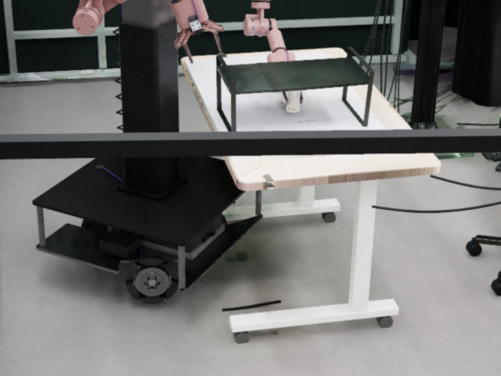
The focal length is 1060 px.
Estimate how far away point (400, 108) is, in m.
5.018
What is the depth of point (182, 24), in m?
2.925
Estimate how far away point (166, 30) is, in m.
3.244
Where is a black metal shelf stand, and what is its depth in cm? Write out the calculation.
Location: (278, 83)
Edges: (216, 92), (372, 86)
Span in pixels = √((372 - 216)² + (92 - 86)²) = 156 px
True span ≈ 48.9 cm
Depth = focal length · true span / span in pixels = 1060 · 48.9 / 156 = 332.3 cm
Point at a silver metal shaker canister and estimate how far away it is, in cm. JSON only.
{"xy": [294, 107], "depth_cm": 328.1}
